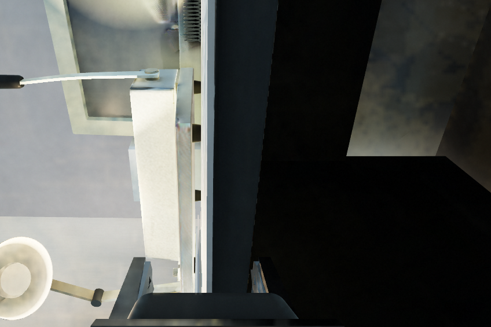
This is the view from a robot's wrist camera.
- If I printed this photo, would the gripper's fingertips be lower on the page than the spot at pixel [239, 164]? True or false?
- True.
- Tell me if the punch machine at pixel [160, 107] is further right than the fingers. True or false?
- false
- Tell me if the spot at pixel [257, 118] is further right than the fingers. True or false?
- true
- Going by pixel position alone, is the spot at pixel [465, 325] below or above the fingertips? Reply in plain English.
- In the picture, the spot at pixel [465, 325] is below the fingertips.
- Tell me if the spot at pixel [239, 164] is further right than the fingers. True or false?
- true
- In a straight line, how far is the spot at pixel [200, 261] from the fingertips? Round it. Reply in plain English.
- roughly 28 centimeters
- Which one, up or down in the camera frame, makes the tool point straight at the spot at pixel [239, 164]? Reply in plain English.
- Up, as the camera sees it.
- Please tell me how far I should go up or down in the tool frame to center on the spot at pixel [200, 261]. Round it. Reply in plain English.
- It's 16 centimeters down in the gripper's frame.
